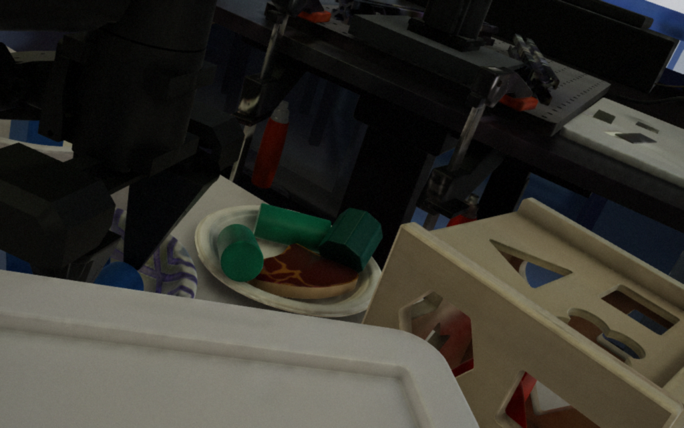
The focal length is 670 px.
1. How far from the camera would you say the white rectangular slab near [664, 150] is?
63.3 cm
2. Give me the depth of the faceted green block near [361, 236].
52.9 cm
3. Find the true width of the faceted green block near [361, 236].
3.9 cm
